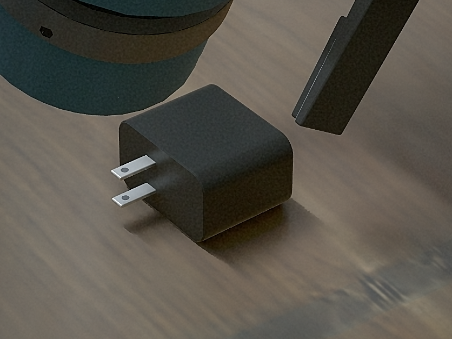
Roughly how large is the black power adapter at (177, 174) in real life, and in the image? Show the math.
Physical span ≈ 6.7 cm
Edge pixels: (113, 202), (279, 130)
Span in the image = √((279 - 113)² + (202 - 130)²) = 181 px
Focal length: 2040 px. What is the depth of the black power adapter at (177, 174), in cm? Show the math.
Distance from the camera = focal length × physical span / span in the image = 2040 × 6.7 / 181 = 75.5 cm
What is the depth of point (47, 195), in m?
0.773
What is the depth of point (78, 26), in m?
0.563
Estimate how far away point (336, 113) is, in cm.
74.1
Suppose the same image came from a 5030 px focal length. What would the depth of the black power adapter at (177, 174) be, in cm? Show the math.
Distance from the camera = focal length × physical span / span in the image = 5030 × 6.7 / 181 = 186.2 cm
